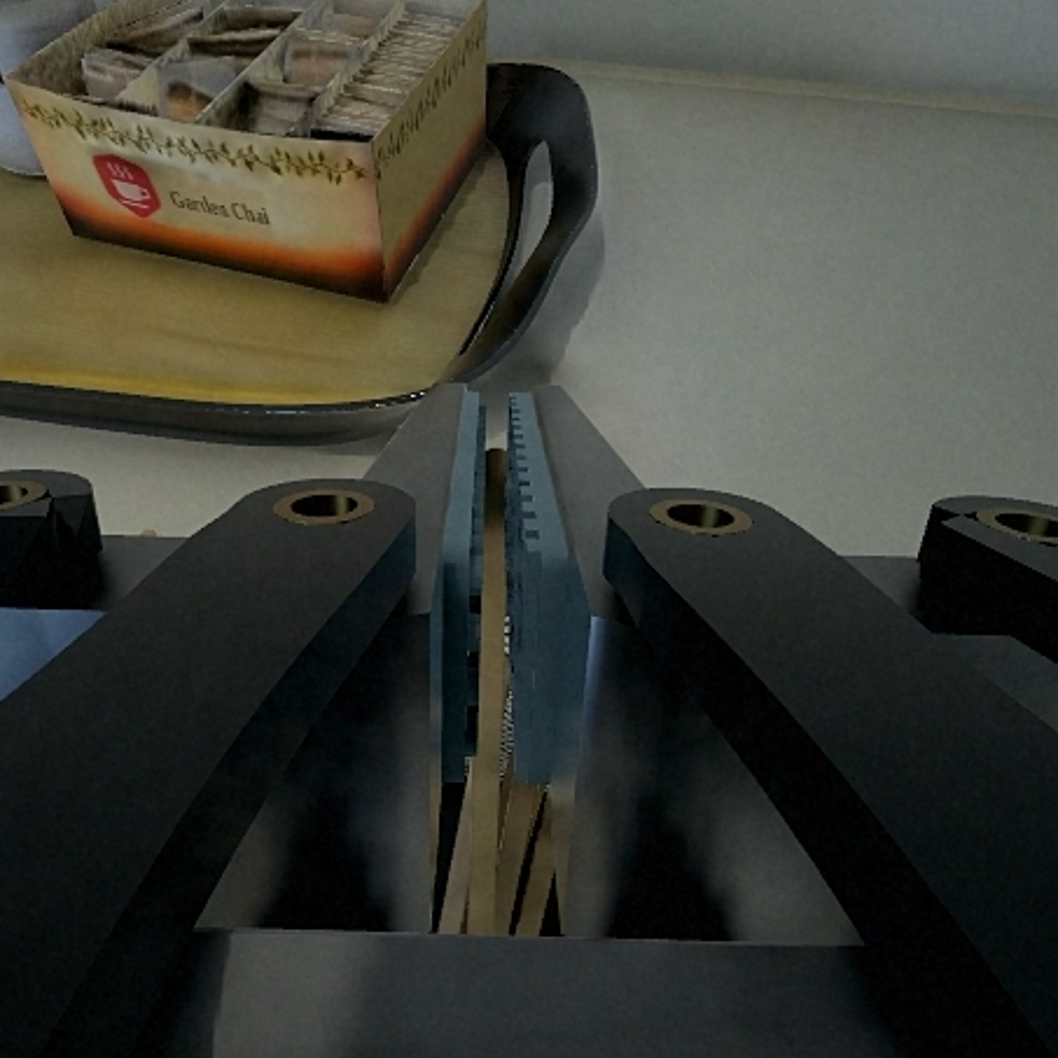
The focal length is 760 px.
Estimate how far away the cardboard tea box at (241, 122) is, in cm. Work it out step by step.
Real size ≈ 21.0 cm
Edge pixels: (7, 89), (481, 156)
Apparent size = √((481 − 7)² + (156 − 89)²) = 479 px
Depth = focal length × real size ÷ apparent size = 760 × 21.0 ÷ 479 = 33.3 cm
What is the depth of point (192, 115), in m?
0.335
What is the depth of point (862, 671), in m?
0.030
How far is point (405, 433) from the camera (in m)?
0.083
